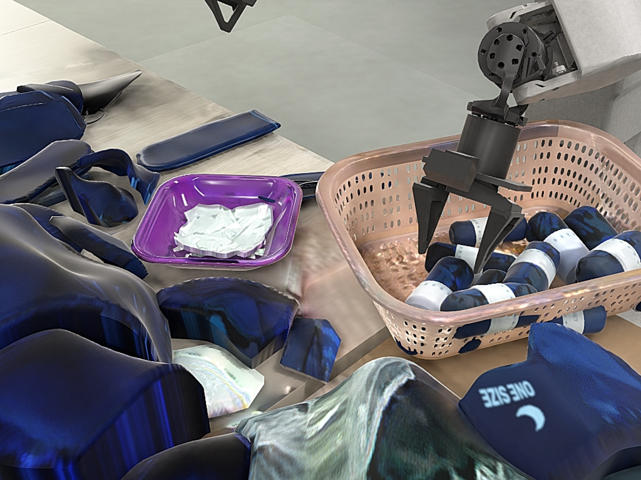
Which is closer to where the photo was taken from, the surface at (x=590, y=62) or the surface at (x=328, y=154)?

The surface at (x=590, y=62) sits closer.

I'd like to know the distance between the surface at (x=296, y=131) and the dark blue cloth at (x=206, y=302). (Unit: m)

Estimated: 1.968 meters.

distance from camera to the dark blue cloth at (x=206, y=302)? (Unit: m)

About 0.852 meters.

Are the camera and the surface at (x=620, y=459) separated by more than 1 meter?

no

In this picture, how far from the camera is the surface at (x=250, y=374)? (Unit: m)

Looks like 0.807 meters.

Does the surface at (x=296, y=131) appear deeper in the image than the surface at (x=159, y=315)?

yes

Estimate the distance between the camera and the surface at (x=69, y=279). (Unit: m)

Close to 0.720 meters.

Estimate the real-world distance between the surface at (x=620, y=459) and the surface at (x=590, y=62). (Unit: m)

My estimate is 0.386 meters.

